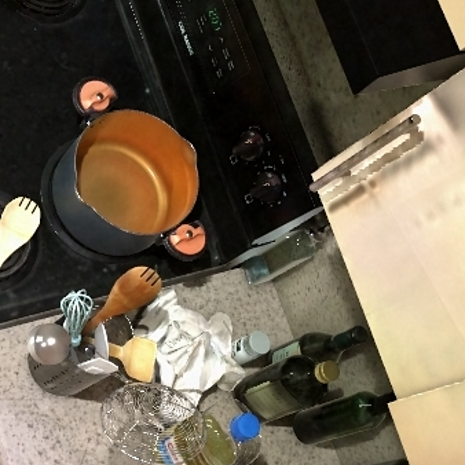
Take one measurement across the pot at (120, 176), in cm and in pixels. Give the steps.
Actual size ≈ 24.9 cm
Edge pixels: (119, 255), (152, 114)
Size in the image = √((152 - 119)² + (255 - 114)²) = 145 px
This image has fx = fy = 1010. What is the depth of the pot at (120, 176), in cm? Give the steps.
Depth = focal length × actual size / size in the image = 1010 × 24.9 / 145 = 173.4 cm
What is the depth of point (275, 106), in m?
1.646
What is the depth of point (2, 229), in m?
1.684
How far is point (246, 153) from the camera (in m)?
1.683
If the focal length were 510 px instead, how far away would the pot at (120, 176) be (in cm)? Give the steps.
Depth = focal length × actual size / size in the image = 510 × 24.9 / 145 = 87.6 cm
